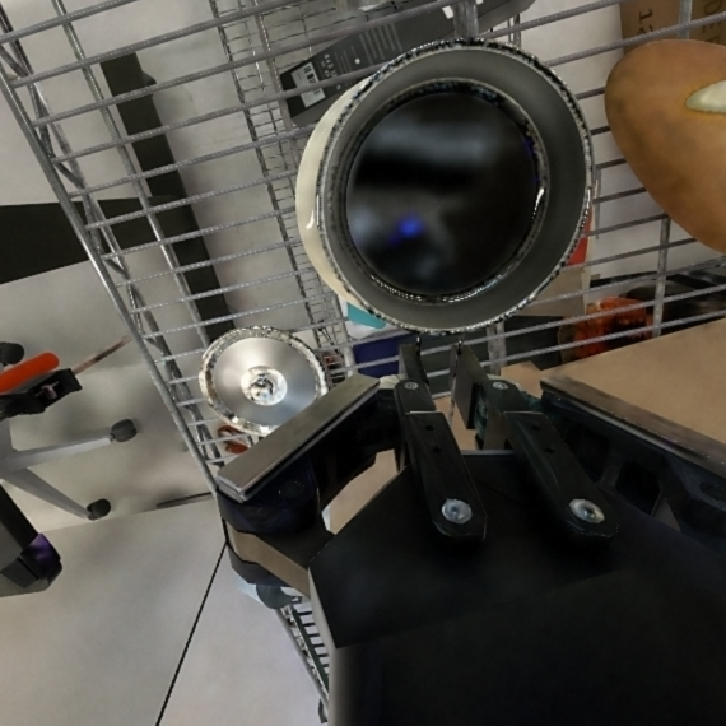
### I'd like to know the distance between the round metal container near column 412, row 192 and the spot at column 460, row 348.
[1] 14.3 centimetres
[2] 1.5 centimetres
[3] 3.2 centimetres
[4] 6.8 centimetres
4

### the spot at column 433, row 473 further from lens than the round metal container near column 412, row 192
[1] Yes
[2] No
2

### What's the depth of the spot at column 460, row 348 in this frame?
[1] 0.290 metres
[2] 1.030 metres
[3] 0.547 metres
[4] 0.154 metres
4

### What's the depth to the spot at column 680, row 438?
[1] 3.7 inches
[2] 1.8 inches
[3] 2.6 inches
1

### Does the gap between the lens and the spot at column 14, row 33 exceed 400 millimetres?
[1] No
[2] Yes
1

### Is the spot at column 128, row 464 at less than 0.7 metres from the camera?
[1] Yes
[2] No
2

